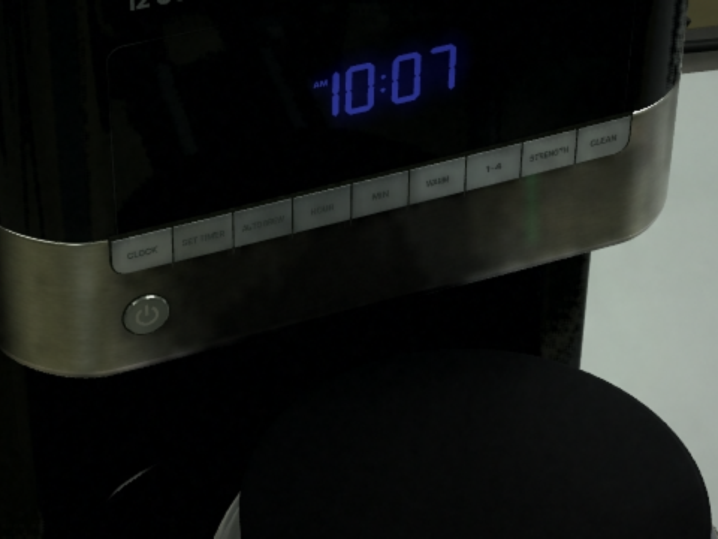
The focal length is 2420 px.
Tell me the distance from the viewpoint to pixel column 54, row 98.
57.9 centimetres

Tell me the distance from the viewpoint to pixel column 75, row 180.
59.4 centimetres

Tell me the distance from the viewpoint to pixel column 418, row 107.
62.1 centimetres

